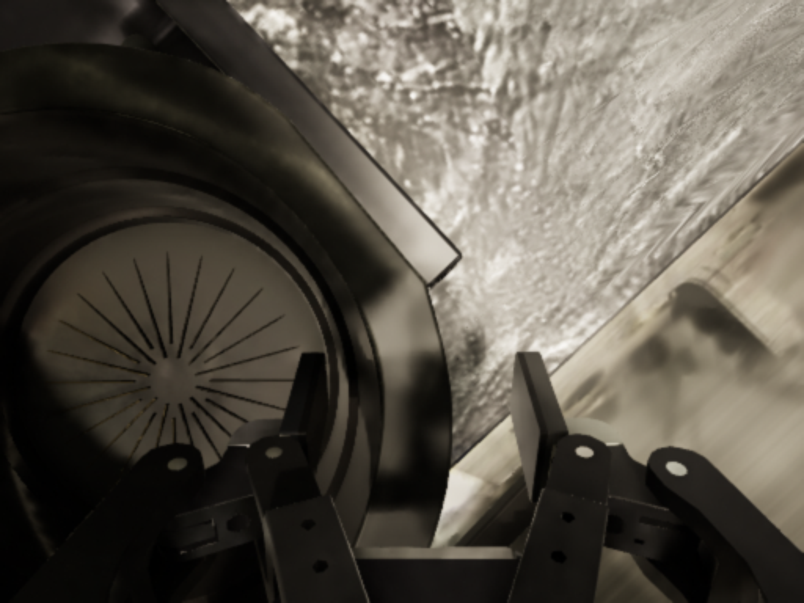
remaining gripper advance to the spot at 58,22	3.6 inches
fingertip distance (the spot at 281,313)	2.8 inches
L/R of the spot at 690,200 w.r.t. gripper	right
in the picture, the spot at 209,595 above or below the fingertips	below
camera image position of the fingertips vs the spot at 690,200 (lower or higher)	lower
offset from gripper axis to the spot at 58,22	5.2 inches left, 3.6 inches up
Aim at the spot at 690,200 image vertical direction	up
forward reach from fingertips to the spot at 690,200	3.3 inches
